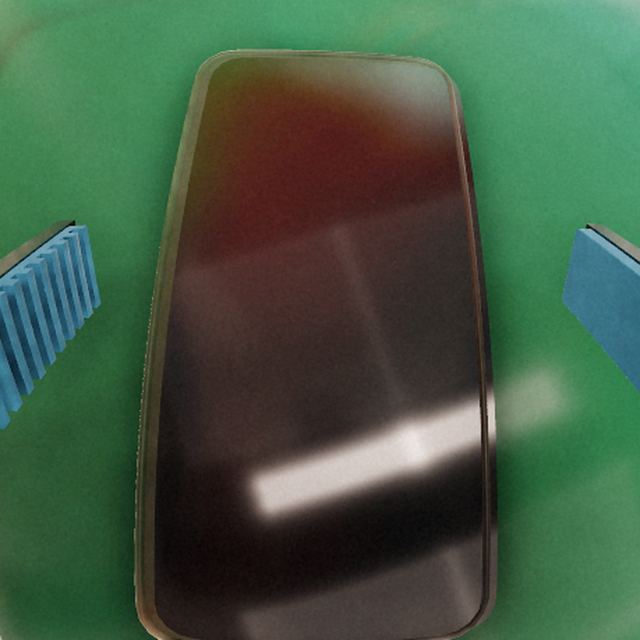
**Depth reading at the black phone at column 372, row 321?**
Approx. 11.3 cm

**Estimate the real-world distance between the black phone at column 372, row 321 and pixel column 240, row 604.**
Approx. 7.3 cm

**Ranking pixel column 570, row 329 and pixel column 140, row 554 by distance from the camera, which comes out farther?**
Pixel column 570, row 329

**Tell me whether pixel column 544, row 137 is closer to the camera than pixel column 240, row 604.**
No

